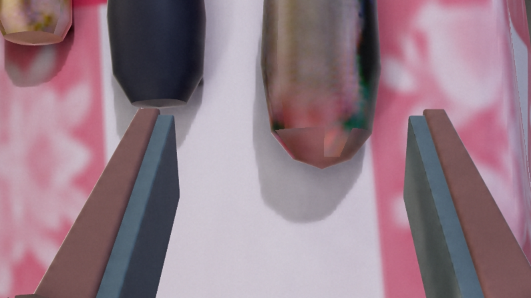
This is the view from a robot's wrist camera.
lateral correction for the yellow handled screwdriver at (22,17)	Left.
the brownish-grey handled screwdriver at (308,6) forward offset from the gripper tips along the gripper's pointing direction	6.4 cm.
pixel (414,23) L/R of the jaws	Right.
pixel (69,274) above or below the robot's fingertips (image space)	Below.
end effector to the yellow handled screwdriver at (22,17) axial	9.4 cm.
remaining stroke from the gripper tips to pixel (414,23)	8.7 cm.
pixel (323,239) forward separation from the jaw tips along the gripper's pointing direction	5.9 cm.
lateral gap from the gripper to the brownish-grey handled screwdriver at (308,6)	0.4 cm to the right.
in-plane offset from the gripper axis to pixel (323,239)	1.0 cm to the right, 6.4 cm down.
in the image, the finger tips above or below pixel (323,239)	Above.
